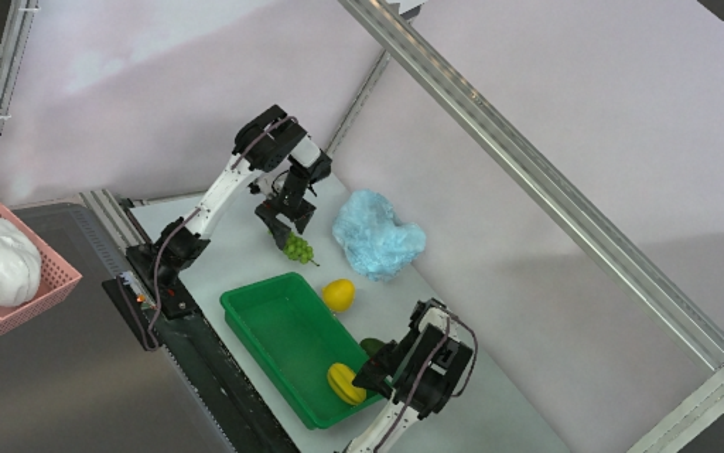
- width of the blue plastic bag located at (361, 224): 23 centimetres.
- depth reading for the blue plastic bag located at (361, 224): 231 centimetres.
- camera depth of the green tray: 198 centimetres.
